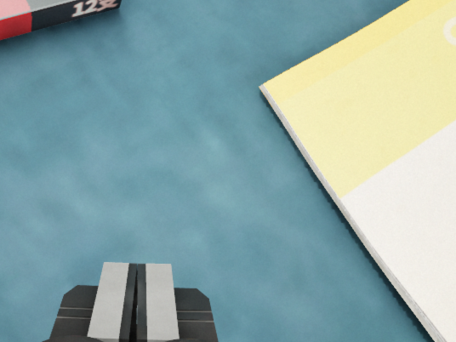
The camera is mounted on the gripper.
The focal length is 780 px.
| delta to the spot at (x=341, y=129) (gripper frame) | 0.069m right, 0.015m up, 0.128m forward |
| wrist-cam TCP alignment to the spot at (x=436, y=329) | 0.097m right, 0.046m down |
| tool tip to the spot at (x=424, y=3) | 0.200m |
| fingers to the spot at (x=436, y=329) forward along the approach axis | 0.098m |
